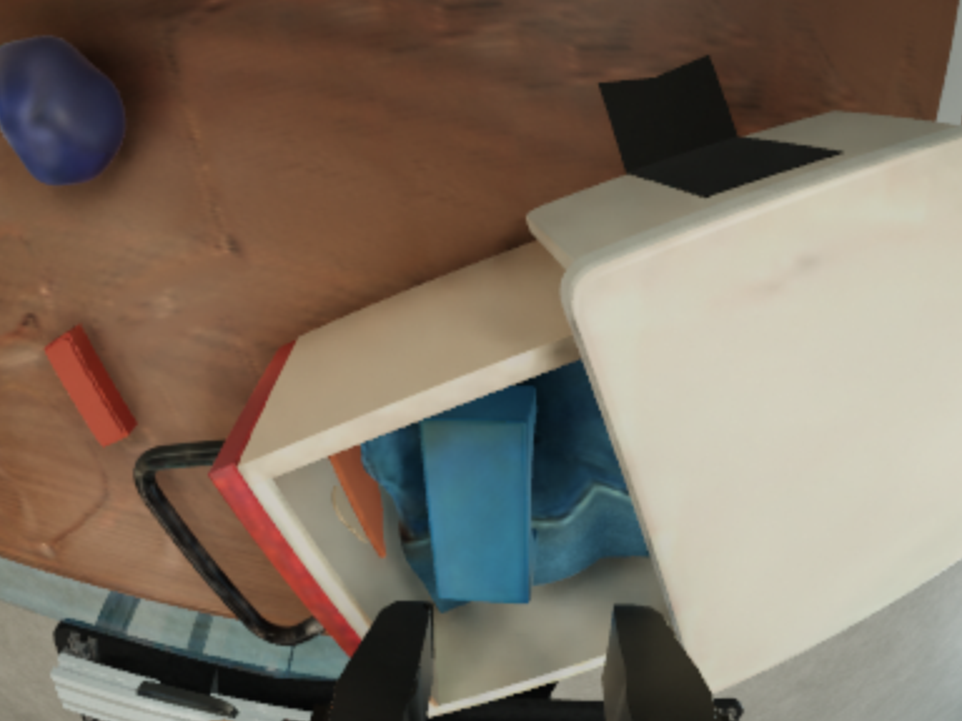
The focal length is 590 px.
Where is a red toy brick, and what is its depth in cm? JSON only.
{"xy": [86, 394], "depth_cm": 18.5}
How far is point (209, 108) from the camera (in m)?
0.160
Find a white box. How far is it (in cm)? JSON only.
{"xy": [767, 464], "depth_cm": 13.1}
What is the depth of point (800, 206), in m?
0.103
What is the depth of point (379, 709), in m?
0.100
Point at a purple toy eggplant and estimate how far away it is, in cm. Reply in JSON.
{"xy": [51, 121], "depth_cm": 11.8}
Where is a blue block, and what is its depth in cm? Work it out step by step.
Position in the image: (499, 536)
Edge pixels: (425, 496), (531, 494)
Apparent size = sqrt((531 - 425)^2 + (496 - 494)^2) = 106 px
Physical size: about 2.9 cm
Depth = focal length * physical size / apparent size = 590 * 2.9 / 106 = 16.1 cm
